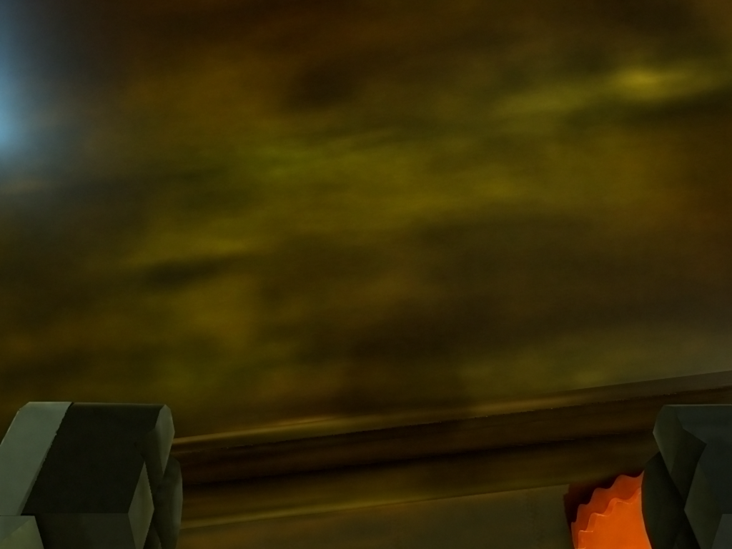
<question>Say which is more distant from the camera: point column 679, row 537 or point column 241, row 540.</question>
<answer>point column 241, row 540</answer>
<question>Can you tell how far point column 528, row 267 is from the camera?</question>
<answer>roughly 16 centimeters</answer>
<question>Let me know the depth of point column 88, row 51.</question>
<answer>roughly 18 centimeters</answer>
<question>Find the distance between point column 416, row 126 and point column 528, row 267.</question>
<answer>roughly 4 centimeters</answer>
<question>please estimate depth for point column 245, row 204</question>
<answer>roughly 17 centimeters</answer>
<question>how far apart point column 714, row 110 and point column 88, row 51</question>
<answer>roughly 12 centimeters</answer>
